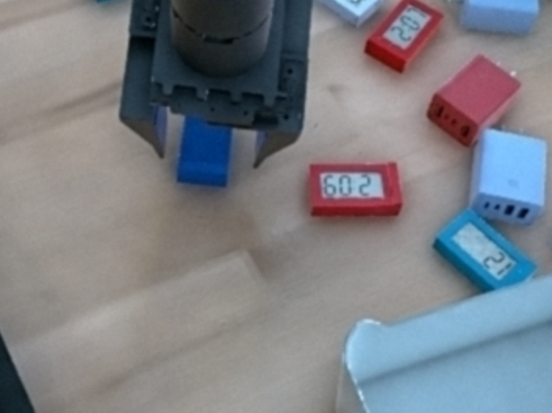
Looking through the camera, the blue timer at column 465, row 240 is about 25.9 inches away.
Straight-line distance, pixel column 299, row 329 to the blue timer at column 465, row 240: 5.0 inches.
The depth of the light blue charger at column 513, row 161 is 26.6 inches.
